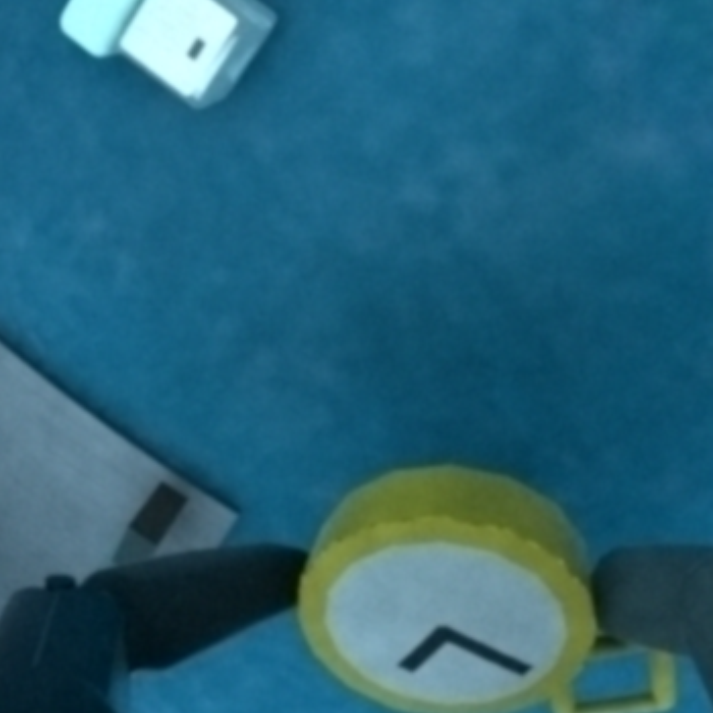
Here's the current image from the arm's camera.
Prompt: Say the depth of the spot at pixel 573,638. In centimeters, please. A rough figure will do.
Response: 10 cm

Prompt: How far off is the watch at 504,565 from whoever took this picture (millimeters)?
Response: 101 mm

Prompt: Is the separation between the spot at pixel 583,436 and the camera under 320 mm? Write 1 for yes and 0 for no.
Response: 1

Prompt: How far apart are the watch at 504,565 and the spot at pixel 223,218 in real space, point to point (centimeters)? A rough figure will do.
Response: 9 cm

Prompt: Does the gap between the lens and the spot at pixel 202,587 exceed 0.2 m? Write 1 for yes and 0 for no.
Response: 0

